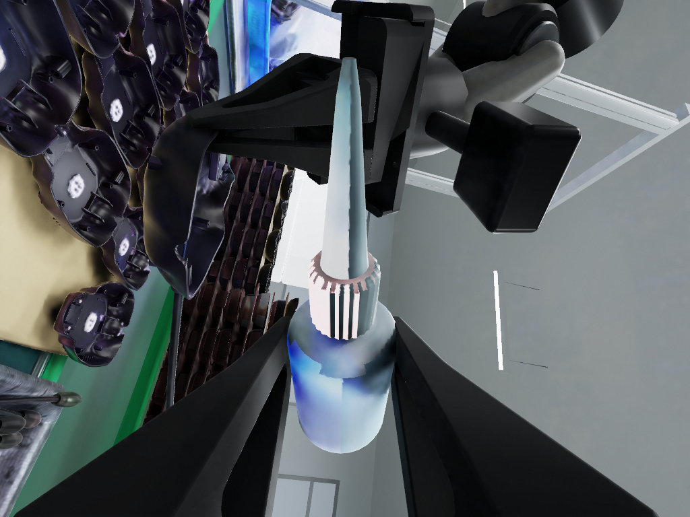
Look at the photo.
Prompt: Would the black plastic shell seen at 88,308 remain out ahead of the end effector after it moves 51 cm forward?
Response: no

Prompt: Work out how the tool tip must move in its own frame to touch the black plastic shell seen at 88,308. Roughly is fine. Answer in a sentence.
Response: Shift 28 cm to the left, 16 cm down and 21 cm forward.

